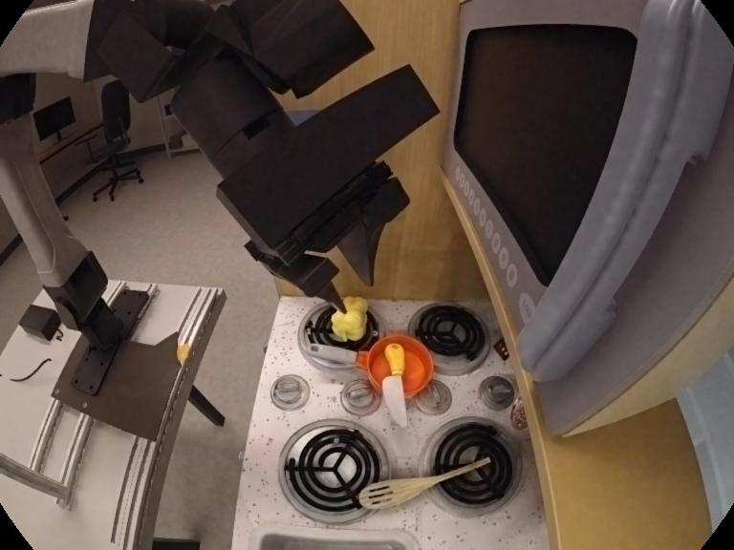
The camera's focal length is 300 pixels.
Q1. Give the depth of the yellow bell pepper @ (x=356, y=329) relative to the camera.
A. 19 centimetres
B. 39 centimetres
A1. B

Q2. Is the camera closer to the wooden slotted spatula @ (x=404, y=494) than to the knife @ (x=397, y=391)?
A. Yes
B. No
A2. A

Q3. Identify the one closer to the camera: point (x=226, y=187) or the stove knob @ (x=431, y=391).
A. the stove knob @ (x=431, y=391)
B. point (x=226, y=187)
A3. B

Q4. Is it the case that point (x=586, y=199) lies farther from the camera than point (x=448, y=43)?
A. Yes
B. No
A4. B

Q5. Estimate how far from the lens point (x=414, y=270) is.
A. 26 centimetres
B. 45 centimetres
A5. B

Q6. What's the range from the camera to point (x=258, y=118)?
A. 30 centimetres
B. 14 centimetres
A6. B

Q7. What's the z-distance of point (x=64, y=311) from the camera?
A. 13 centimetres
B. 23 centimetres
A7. B

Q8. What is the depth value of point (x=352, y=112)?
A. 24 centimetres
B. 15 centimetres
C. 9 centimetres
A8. C

